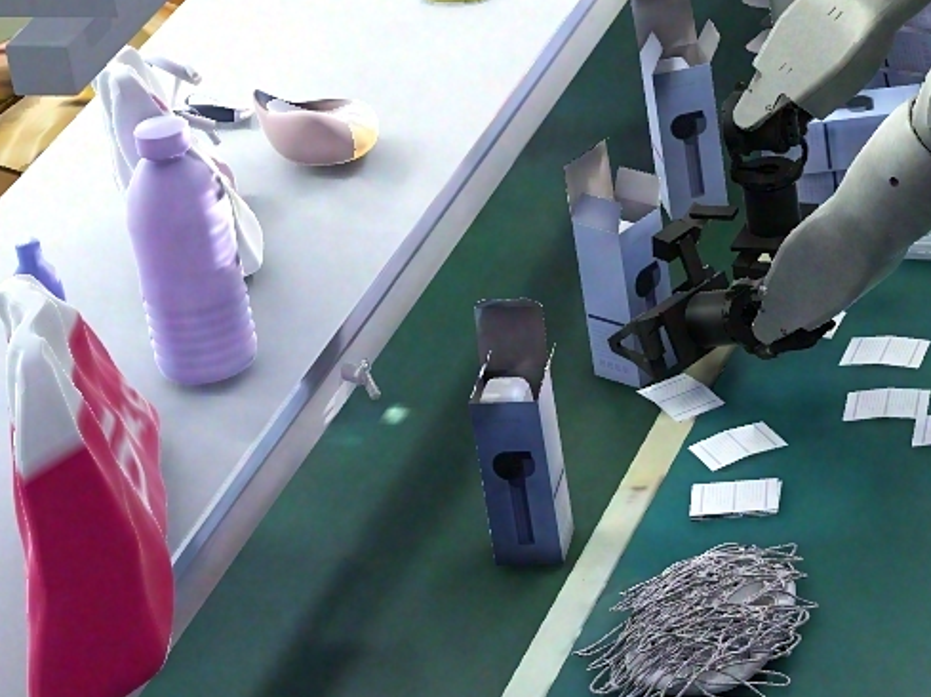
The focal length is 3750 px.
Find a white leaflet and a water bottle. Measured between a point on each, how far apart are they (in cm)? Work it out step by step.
White leaflet: pixel (897, 357), depth ≈ 389.1 cm
Water bottle: pixel (164, 181), depth ≈ 293.8 cm
Difference across the image ≈ 67.4 cm
Depth difference = 389.1 - 293.8 = 95.3 cm
Distance = √(difference across the image² + depth difference²) = √(67.4² + 95.3²) = 116.7 cm
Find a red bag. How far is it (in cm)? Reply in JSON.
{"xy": [118, 555], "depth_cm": 258.8}
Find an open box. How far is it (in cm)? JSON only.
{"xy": [669, 14], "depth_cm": 421.4}
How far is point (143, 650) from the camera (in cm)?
260.2
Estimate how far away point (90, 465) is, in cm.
257.6
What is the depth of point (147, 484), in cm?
277.0
